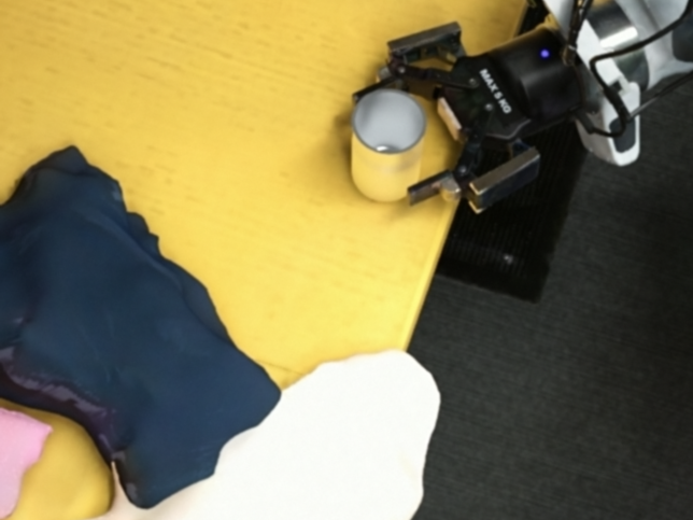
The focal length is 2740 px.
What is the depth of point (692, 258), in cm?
299.2
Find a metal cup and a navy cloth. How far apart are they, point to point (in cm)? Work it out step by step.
Metal cup: pixel (398, 139), depth ~ 216.5 cm
Navy cloth: pixel (151, 387), depth ~ 201.1 cm
Difference in the image plane ~ 26.2 cm
Depth difference = 216.5 - 201.1 = 15.4 cm
Total distance = sqrt(difference in the image plane**2 + depth difference**2) = sqrt(26.2**2 + 15.4**2) = 30.4 cm
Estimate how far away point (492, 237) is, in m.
2.993
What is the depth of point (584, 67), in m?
2.134
